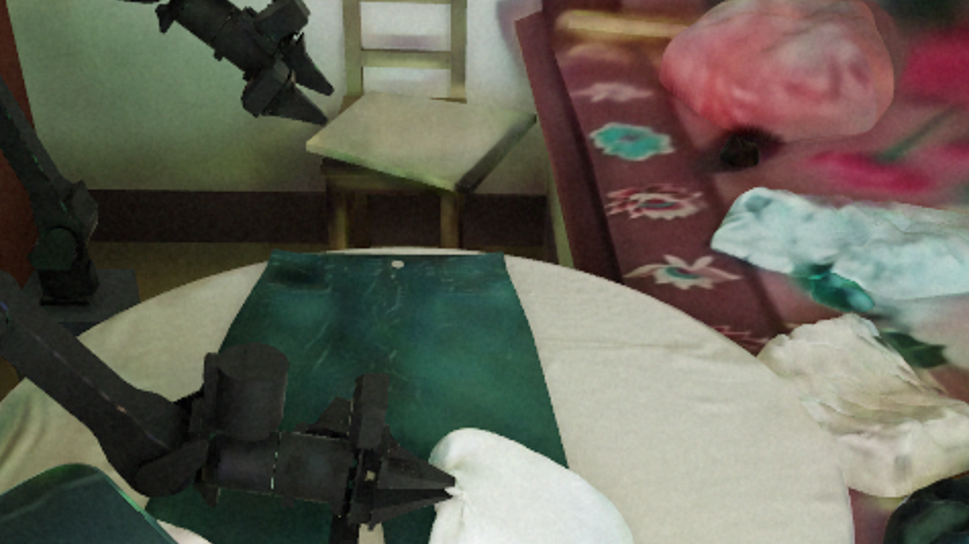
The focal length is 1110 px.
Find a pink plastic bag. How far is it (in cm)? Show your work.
Pixel: (798, 58)
Endpoints: (661, 66), (893, 66)
Apparent size = 893 − 661 = 232 px
True size ≈ 46.7 cm
Distance = focal length × true size ÷ apparent size = 1110 × 46.7 ÷ 232 = 223.4 cm
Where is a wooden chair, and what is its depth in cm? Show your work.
Pixel: (390, 149)
Endpoints: (340, 107), (528, 113)
Apparent size = √((528 − 340)² + (113 − 107)²) = 188 px
True size ≈ 47.2 cm
Distance = focal length × true size ÷ apparent size = 1110 × 47.2 ÷ 188 = 278.7 cm
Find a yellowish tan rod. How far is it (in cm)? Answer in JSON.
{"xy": [602, 23], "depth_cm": 259.6}
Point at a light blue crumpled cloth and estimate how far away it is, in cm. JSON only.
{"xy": [853, 239], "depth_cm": 177.4}
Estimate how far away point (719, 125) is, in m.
2.185
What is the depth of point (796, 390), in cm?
142.2
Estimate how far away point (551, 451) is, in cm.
125.7
